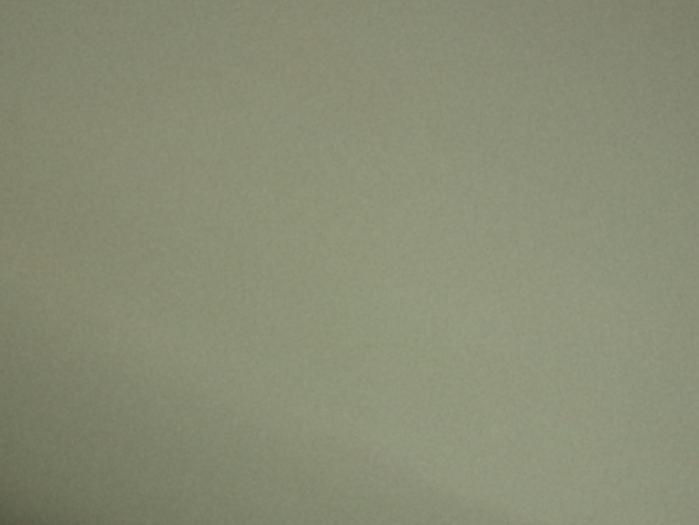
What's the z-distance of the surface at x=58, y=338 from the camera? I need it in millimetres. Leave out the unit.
388
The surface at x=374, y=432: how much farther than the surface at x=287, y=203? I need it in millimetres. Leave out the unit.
78
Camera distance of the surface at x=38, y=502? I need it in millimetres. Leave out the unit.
501
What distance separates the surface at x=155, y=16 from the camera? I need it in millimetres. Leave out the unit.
264
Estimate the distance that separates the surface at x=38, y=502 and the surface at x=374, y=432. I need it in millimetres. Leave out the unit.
134
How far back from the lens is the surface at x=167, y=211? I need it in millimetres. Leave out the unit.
318
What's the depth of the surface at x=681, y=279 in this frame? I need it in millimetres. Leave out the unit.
284
